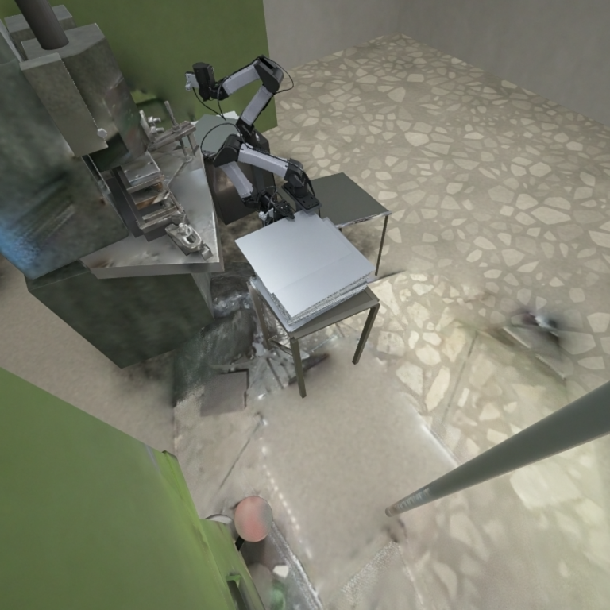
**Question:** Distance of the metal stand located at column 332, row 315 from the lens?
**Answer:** 1.46 m

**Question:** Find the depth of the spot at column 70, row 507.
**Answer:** 0.46 m

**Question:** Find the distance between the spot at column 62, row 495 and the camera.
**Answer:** 0.46 m

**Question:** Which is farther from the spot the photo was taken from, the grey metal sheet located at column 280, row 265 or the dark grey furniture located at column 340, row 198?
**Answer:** the dark grey furniture

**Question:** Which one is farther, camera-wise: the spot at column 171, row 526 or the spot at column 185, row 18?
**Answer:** the spot at column 185, row 18

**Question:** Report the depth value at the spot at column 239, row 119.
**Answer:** 1.64 m

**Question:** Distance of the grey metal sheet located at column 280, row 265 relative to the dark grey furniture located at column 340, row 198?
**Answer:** 0.78 m

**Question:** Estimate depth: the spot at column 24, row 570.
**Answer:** 0.34 m

